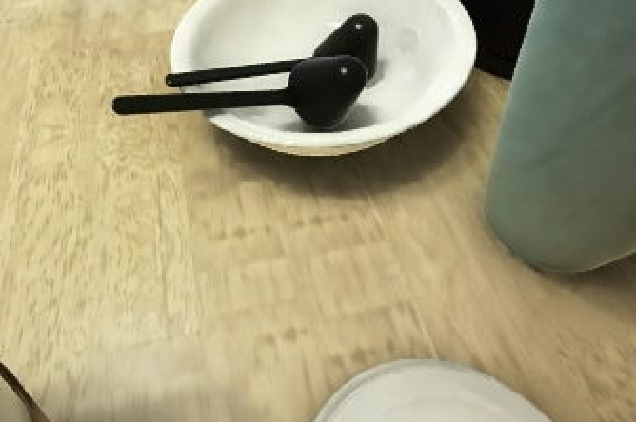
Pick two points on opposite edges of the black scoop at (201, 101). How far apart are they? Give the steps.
Actual size ≈ 10.0 cm
Endpoints: (112, 108), (363, 90)
Size in the image = √((363 − 112)² + (108 − 90)²) = 252 px
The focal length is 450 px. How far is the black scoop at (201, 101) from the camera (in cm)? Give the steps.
Depth = focal length × actual size / size in the image = 450 × 10.0 / 252 = 17.9 cm
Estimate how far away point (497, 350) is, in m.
0.160
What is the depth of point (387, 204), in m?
0.198
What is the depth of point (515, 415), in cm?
13.3
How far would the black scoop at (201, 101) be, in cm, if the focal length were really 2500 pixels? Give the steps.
Depth = focal length × actual size / size in the image = 2500 × 10.0 / 252 = 99.2 cm
